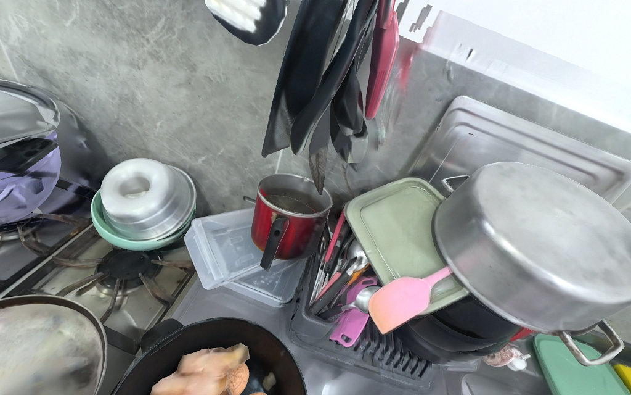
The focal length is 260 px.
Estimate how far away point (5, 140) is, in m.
0.39
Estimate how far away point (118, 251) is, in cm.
55.9
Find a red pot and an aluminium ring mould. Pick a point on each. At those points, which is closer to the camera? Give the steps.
Red pot: at (298, 232), depth ≈ 42.4 cm
Aluminium ring mould: at (148, 188), depth ≈ 53.1 cm
Depths: 42.4 < 53.1
Closer to the camera: red pot
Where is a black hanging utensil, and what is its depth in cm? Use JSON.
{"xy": [323, 28], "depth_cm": 16.4}
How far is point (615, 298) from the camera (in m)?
0.24
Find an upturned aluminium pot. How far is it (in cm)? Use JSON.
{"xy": [580, 249], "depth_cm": 27.0}
